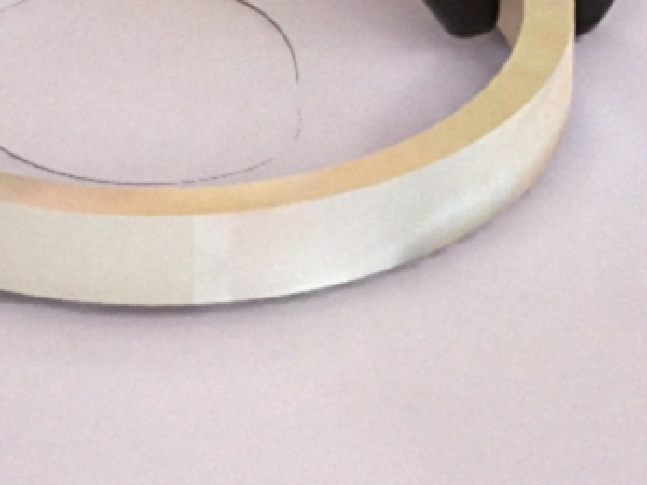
Prompt: How far does the camera sit from the cream ring located at [49, 241]? Round it.
Response: 64 centimetres

Prompt: Please report the distance between the lens and the spot at pixel [192, 243]. Round it.
Response: 64 centimetres

Prompt: How far does the camera sit from the spot at pixel [547, 340]? Round it.
Response: 64 centimetres

Prompt: distance camera the spot at pixel [258, 71]
Round it.
Response: 69 centimetres

Prompt: Not the pixel distance, the real one: how far is the spot at pixel [547, 340] from the cream ring located at [49, 241]? Round it.
Response: 5 centimetres

Prompt: What's the as-the-crow-flies distance from the spot at pixel [332, 97] to the spot at pixel [258, 71]? Round it.
Response: 1 centimetre

Prompt: the depth at the spot at pixel [127, 303]? Round it.
Response: 64 centimetres

